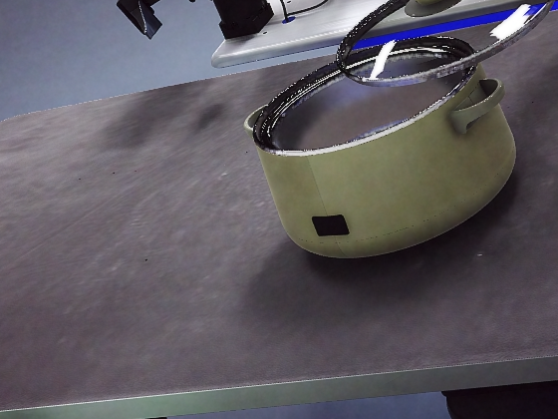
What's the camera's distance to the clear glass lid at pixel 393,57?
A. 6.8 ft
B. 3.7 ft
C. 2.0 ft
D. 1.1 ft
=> A
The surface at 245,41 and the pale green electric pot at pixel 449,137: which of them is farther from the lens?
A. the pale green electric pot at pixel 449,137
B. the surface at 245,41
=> B
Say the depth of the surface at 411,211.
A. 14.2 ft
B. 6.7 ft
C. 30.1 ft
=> B
